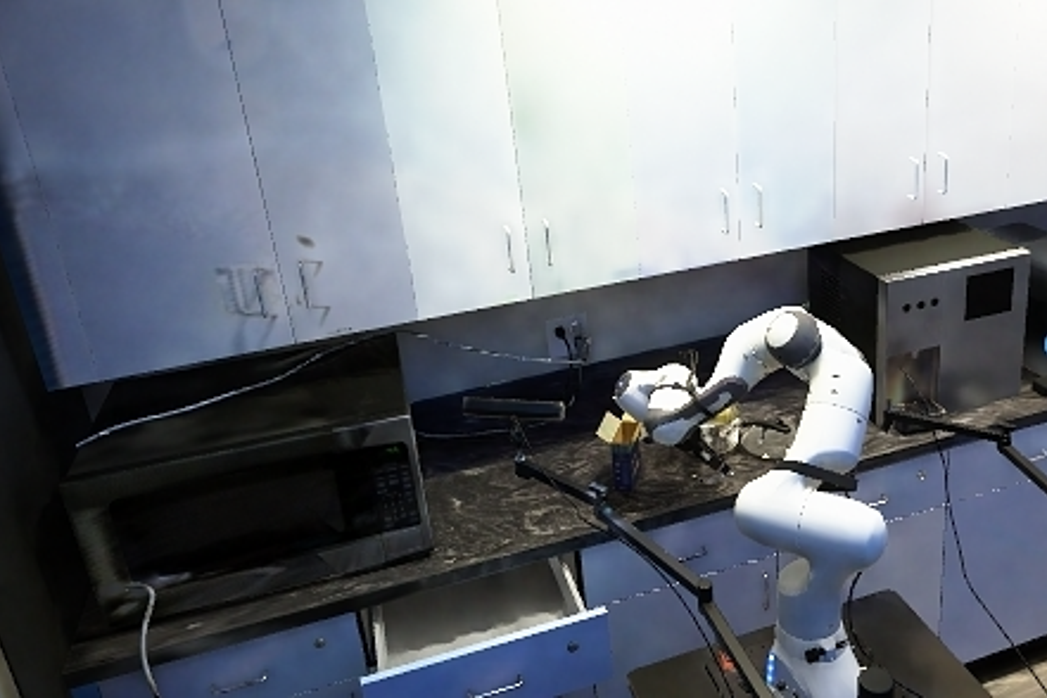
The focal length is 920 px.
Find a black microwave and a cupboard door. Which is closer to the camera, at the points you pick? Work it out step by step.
Black microwave: pixel (195, 506), depth ≈ 179.5 cm
Cupboard door: pixel (578, 157), depth ≈ 204.6 cm
Compare the depths: 179.5 < 204.6
Closer: black microwave
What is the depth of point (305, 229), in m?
1.902
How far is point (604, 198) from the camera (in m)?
2.096
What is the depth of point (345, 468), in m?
1.864
